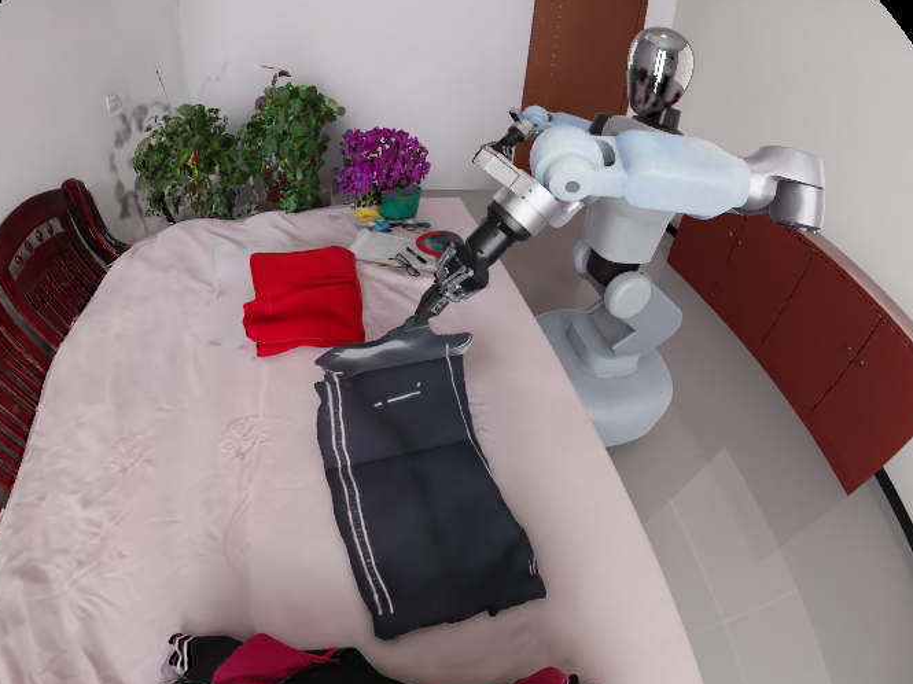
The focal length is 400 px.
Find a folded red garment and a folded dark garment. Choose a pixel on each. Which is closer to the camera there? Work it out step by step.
Folded red garment: pixel (321, 279), depth ≈ 96.4 cm
Folded dark garment: pixel (445, 569), depth ≈ 56.2 cm
Comparison: 56.2 < 96.4
Closer to the camera: folded dark garment
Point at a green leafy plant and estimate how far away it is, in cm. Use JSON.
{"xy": [214, 154], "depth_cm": 120.9}
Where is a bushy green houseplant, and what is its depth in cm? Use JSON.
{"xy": [286, 122], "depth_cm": 123.6}
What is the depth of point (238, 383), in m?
0.82
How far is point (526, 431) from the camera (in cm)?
76.7
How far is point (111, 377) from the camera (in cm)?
80.0
